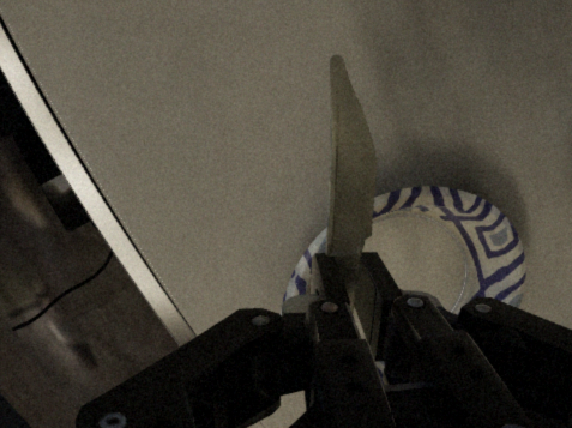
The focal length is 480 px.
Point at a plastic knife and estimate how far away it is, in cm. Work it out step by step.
Pixel: (356, 172)
Edge pixels: (328, 183), (375, 184)
Size in the image = sqrt((375 - 328)**2 + (184 - 183)**2) = 47 px
Actual size ~ 1.6 cm
Depth = focal length * actual size / size in the image = 480 * 1.6 / 47 = 16.3 cm
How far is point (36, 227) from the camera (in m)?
1.225
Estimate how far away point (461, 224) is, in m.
0.261
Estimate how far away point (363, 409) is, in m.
0.074
